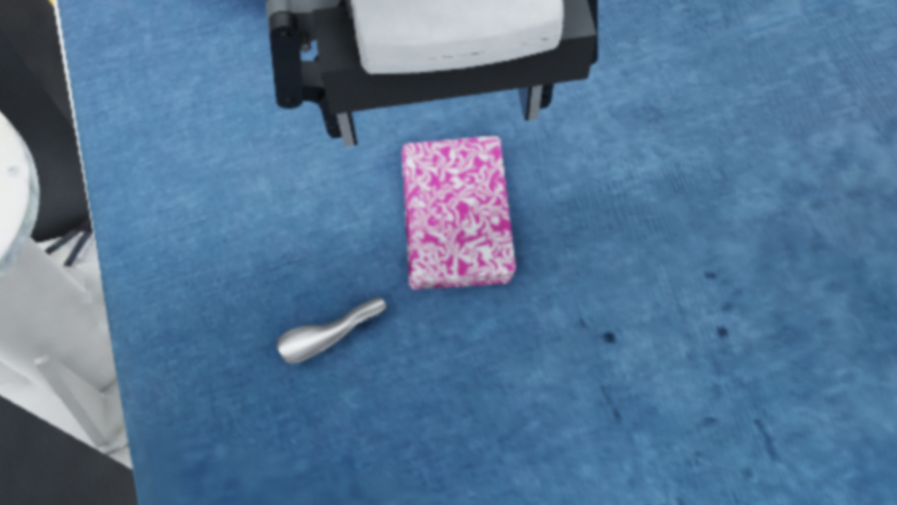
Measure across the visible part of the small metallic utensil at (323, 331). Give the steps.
Physical span: about 6.2 cm
Edges: (280, 353), (384, 301)
Span in the image = sqrt((384 - 280)^2 + (353 - 301)^2) = 116 px
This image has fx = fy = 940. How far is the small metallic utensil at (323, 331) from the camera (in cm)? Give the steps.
Distance from the camera = focal length * physical span / span in the image = 940 * 6.2 / 116 = 50.2 cm
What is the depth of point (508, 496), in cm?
47.9
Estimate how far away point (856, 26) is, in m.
0.604
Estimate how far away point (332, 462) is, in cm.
48.4
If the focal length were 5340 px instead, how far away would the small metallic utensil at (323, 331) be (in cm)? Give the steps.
Distance from the camera = focal length * physical span / span in the image = 5340 * 6.2 / 116 = 285.4 cm
